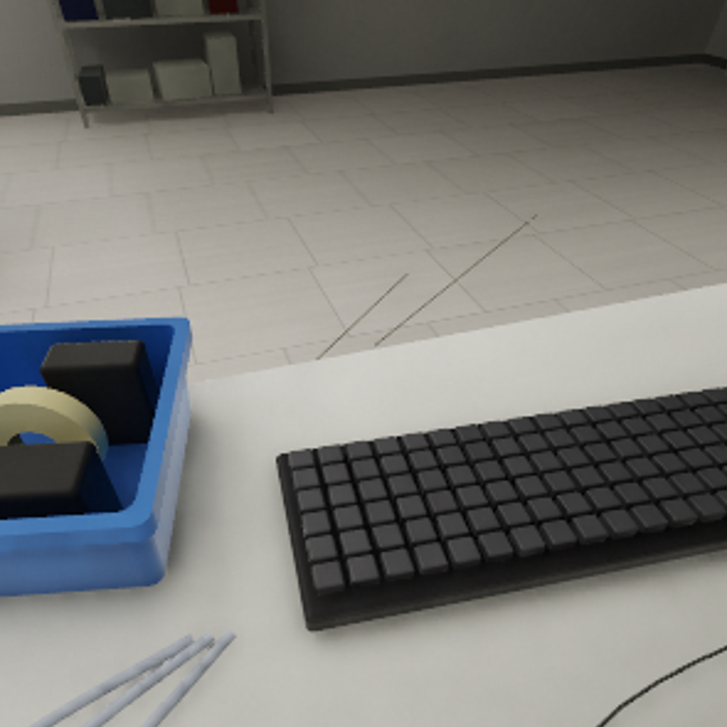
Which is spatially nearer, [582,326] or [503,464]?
[503,464]

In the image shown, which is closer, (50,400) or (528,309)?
(50,400)

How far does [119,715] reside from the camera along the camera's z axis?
224mm

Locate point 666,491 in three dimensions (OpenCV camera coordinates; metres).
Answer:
(0.181, 0.080, 0.322)

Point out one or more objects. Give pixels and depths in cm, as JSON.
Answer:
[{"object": "keyboard", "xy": [469, 494], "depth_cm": 31.4}]

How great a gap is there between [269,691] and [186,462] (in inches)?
6.68

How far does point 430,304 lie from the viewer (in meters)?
1.964

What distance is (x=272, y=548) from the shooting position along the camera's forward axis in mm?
303

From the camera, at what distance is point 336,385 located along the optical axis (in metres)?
0.431

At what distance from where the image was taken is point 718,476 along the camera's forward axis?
0.333 meters

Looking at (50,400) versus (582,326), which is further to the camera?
(582,326)

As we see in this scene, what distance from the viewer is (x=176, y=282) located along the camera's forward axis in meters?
2.042

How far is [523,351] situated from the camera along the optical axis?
478mm

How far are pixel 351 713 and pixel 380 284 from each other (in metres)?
1.892

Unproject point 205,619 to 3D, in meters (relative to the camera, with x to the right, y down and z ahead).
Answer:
(-0.085, 0.139, 0.265)

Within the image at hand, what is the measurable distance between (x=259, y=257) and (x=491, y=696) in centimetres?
211.6

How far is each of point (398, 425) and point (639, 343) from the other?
0.805 feet

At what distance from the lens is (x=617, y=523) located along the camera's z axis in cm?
30.1
